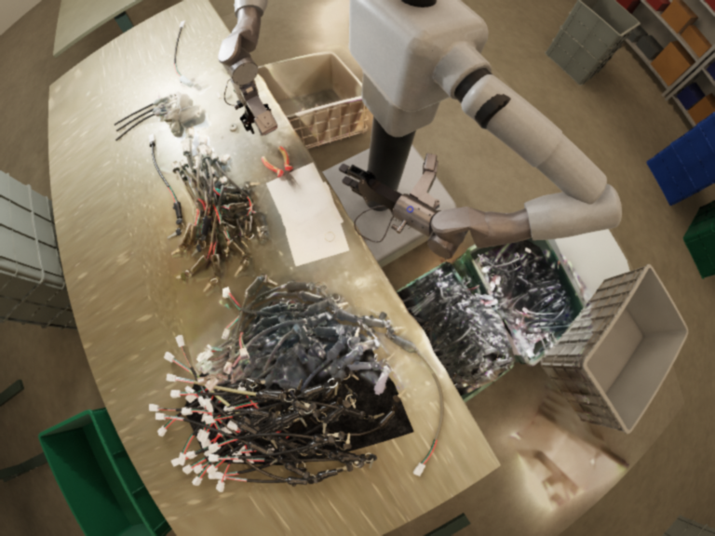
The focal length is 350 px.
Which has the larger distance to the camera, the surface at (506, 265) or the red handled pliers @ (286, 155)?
The surface at (506, 265)
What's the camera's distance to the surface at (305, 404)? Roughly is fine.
74 centimeters
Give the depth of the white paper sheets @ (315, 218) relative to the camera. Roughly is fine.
92 centimeters
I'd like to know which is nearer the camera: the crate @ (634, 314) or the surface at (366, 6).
The surface at (366, 6)
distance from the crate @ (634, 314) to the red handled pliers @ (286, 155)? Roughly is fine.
164 centimeters
